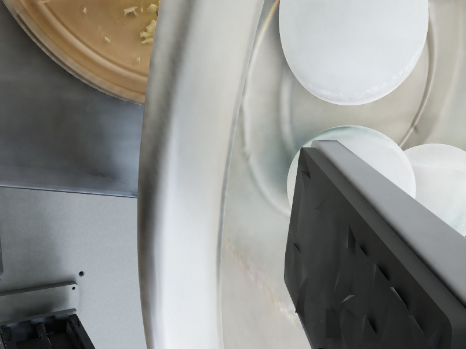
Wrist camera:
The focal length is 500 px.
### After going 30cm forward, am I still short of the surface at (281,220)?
No

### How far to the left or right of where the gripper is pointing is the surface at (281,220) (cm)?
5.1cm to the right.

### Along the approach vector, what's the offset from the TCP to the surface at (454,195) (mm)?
101mm along the approach axis.

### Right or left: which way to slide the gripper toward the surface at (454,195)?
Right, as far as I can tell.

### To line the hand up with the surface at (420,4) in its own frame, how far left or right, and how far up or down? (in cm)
It's 7.5cm to the right and 2.9cm up.

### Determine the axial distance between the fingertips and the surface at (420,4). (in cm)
About 7.4cm.

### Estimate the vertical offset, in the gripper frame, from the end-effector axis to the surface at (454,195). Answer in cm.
The gripper should go 4.1cm down.

